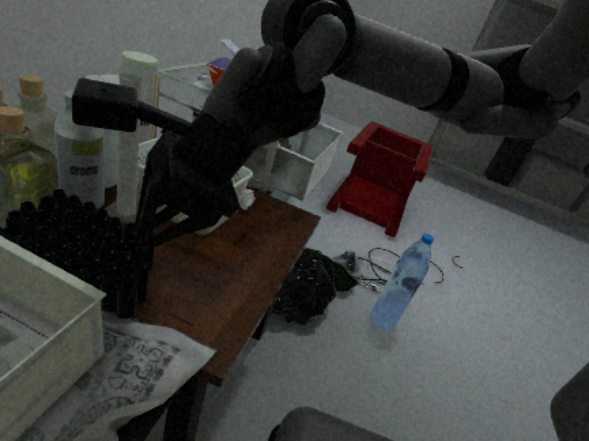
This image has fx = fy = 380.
The red seat at x=377, y=177 from the small black bottle at x=129, y=297, distance?

~145.9 cm

How far does pixel x=202, y=117 sit from pixel x=112, y=399?

~27.1 cm

Say the depth of pixel x=113, y=238.

~47.9 cm

Give an estimate of the distance between pixel x=157, y=196 and pixel x=230, y=143.

~7.5 cm

